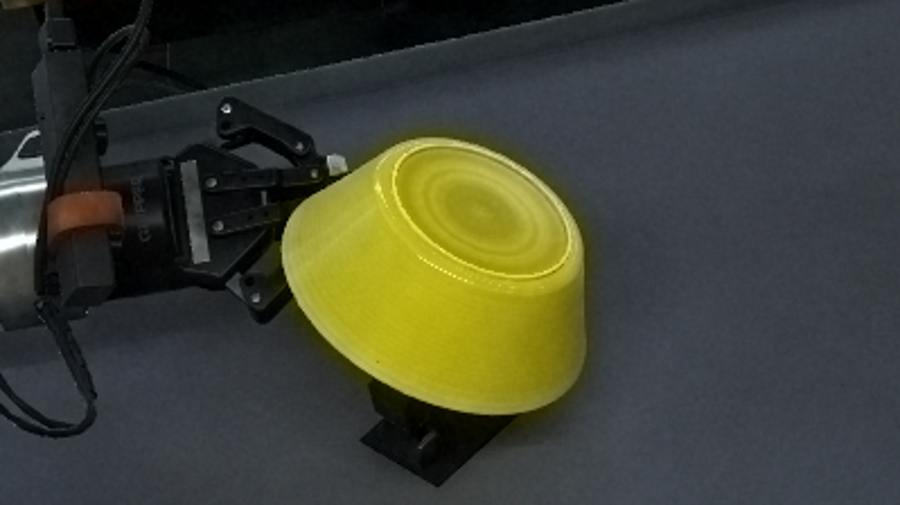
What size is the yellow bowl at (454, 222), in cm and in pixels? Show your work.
True size ~ 15.7 cm
Edge pixels: (287, 276), (584, 276)
Apparent size = 584 - 287 = 297 px
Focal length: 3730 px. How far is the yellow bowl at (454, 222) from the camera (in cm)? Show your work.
Distance = focal length * true size / apparent size = 3730 * 15.7 / 297 = 197.2 cm
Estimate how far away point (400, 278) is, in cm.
193.9
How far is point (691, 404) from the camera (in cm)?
205.0
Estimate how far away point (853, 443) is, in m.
2.004
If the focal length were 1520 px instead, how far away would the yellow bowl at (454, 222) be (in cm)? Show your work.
Distance = focal length * true size / apparent size = 1520 * 15.7 / 297 = 80.4 cm
